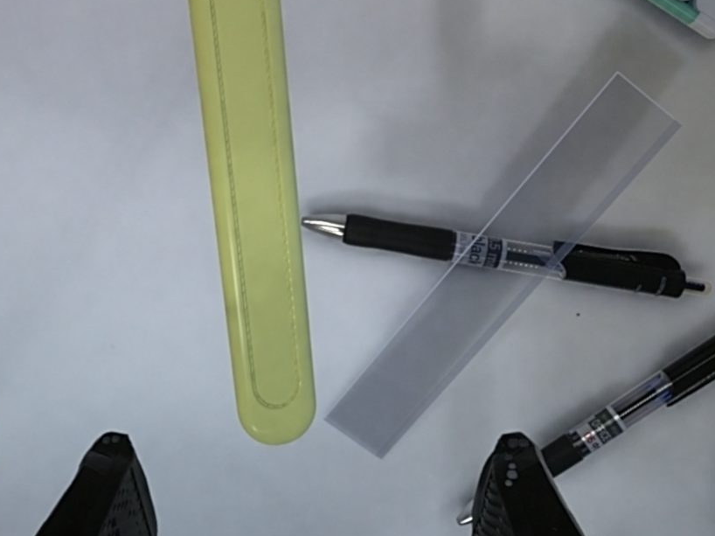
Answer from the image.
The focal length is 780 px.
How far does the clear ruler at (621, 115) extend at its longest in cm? 16
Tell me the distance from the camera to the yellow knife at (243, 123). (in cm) 13
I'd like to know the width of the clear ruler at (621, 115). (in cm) 3
